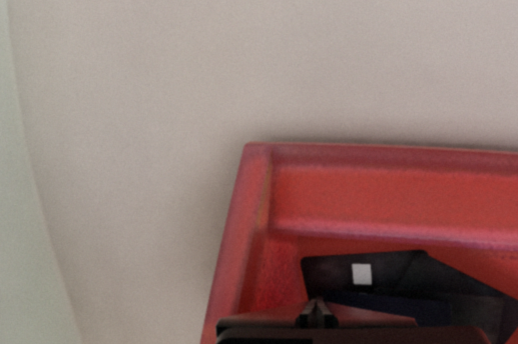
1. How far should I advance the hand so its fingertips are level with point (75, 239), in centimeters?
5.1 centimeters
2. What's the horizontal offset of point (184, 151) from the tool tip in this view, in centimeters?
left: 5.8 centimeters
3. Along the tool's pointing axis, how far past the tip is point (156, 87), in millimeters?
25 millimeters
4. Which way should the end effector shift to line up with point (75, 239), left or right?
left
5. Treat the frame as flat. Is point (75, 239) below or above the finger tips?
above
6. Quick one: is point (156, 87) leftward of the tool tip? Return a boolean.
true
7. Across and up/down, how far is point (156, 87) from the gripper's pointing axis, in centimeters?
left: 7.0 centimeters and up: 9.4 centimeters
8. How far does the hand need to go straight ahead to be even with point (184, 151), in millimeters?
26 millimeters
